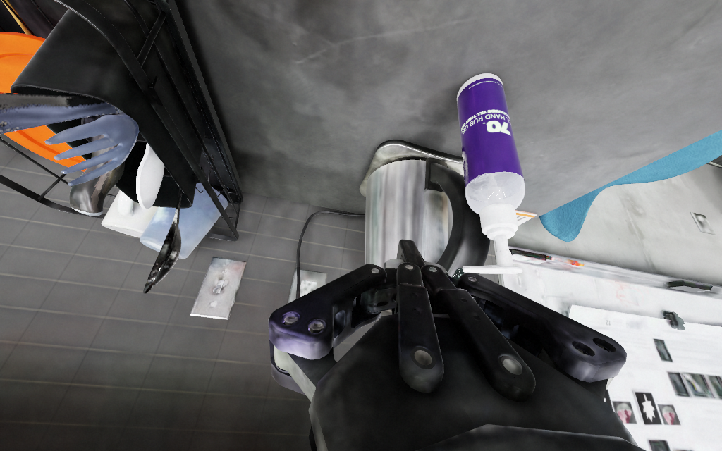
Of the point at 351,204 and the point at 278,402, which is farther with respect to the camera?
the point at 351,204

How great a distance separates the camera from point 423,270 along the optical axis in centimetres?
12.0

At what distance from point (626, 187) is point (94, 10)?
5.767ft

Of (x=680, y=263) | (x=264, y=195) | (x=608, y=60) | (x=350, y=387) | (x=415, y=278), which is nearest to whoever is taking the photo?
(x=350, y=387)

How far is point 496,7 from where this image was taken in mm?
204

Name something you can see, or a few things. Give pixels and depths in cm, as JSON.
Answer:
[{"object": "black spoon", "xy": [170, 256], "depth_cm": 21.4}, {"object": "blue utensil", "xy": [125, 132], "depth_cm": 14.6}, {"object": "purple bottle", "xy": [503, 170], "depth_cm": 19.6}, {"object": "black dish rack", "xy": [85, 13], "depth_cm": 13.0}, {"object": "board rubber", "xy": [695, 287], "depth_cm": 86.5}]

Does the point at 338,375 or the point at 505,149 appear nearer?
the point at 338,375

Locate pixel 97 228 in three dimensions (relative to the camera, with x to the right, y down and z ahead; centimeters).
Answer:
(-50.2, 0.6, 45.0)

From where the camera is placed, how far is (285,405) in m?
0.41

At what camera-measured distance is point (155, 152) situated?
0.19 meters

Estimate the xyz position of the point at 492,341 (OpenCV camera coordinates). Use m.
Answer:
(0.041, 0.036, 0.074)

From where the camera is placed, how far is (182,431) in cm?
36.7

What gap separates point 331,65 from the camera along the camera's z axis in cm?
26.3

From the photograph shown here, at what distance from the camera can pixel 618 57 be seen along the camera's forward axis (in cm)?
22.8

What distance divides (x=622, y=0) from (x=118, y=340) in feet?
2.46

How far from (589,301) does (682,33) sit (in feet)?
2.93

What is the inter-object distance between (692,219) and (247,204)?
1.98 m

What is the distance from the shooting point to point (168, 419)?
1.209 feet
